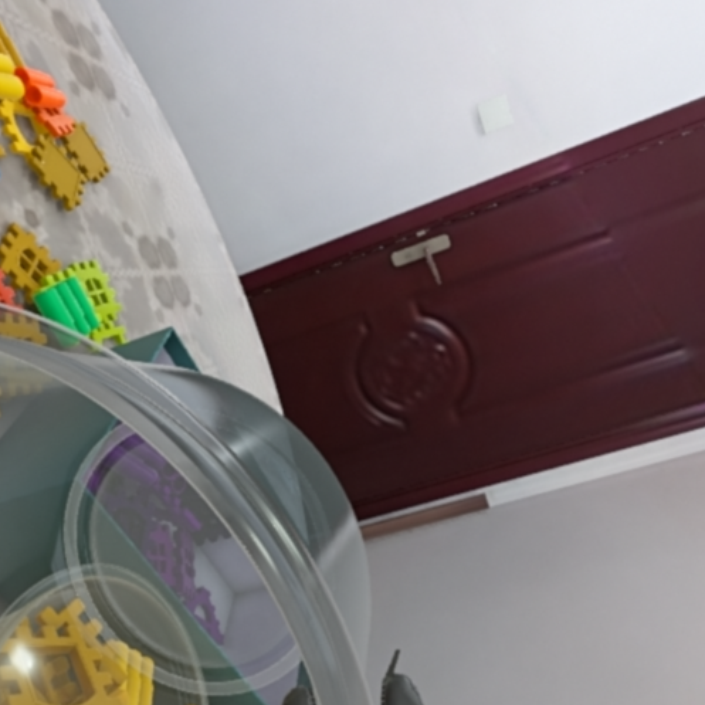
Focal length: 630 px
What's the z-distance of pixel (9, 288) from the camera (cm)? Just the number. 44.0
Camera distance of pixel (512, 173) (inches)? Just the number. 74.8
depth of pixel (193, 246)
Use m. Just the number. 0.770
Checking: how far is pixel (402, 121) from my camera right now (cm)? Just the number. 191.2
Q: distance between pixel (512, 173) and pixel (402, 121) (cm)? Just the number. 36.8
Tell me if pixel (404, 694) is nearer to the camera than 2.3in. No.
